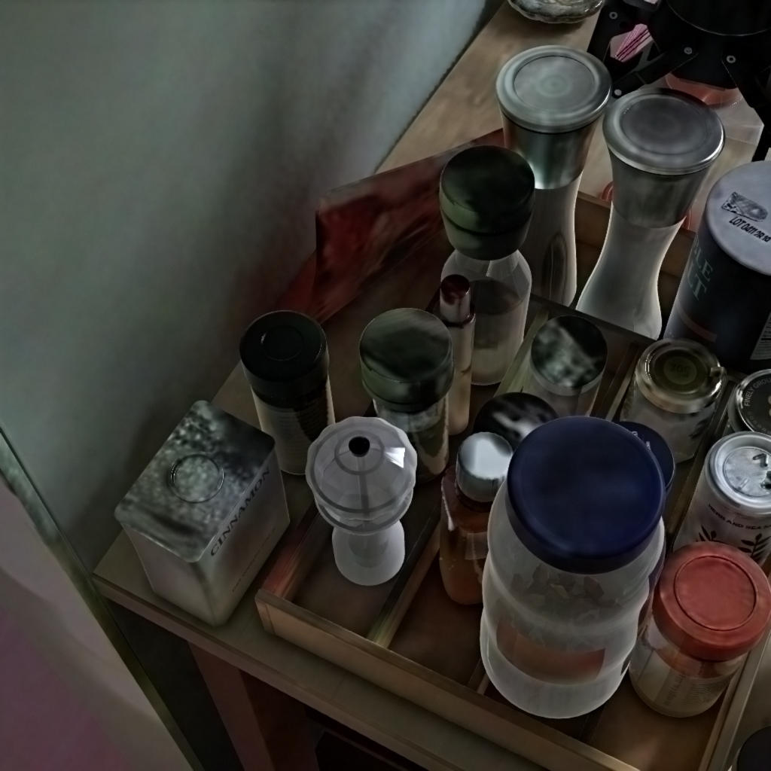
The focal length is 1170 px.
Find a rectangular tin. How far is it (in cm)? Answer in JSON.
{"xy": [202, 563], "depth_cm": 61.4}
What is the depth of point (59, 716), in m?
1.577
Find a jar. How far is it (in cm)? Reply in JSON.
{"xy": [584, 512], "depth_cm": 46.8}
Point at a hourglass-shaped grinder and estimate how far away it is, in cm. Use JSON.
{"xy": [653, 185], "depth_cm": 64.2}
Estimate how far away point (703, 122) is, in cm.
63.8
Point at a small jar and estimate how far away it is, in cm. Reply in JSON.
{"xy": [688, 391], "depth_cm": 67.9}
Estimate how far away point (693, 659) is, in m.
0.578
